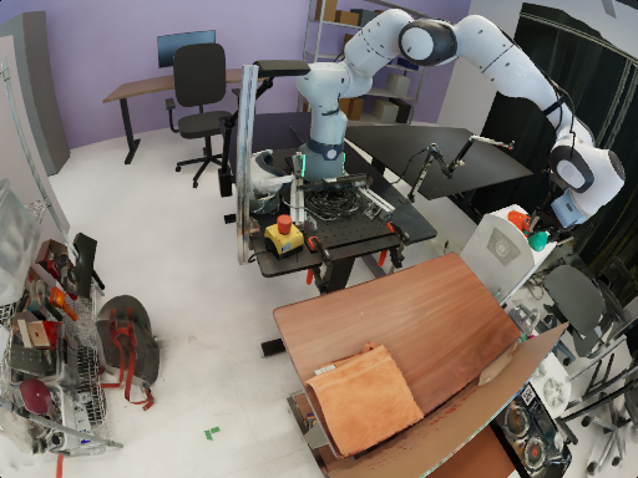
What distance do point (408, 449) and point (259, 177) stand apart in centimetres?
73.4

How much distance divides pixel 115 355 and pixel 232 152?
3.554 ft

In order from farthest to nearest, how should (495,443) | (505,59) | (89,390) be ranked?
1. (89,390)
2. (495,443)
3. (505,59)

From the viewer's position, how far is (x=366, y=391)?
17.31 inches

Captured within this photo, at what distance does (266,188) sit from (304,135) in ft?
2.294

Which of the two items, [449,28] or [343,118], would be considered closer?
[449,28]

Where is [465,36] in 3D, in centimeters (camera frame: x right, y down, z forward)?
(28.4, -39.3, 37.6)

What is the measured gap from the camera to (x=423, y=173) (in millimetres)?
910

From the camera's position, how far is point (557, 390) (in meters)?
0.703

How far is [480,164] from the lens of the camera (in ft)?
4.909

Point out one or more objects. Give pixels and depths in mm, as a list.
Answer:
- yellow stop box (283, 245): 678 mm
- orange folded towel (373, 411): 411 mm
- rucksack (127, 326): 1007 mm

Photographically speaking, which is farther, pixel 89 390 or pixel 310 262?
pixel 89 390

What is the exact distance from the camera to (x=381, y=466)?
326 mm

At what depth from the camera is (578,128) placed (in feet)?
1.222

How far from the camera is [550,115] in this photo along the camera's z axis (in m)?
0.423

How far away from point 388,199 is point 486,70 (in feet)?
2.039

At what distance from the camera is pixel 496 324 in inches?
24.12

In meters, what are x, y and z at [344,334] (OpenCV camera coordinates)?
(0.054, 0.203, 0.559)
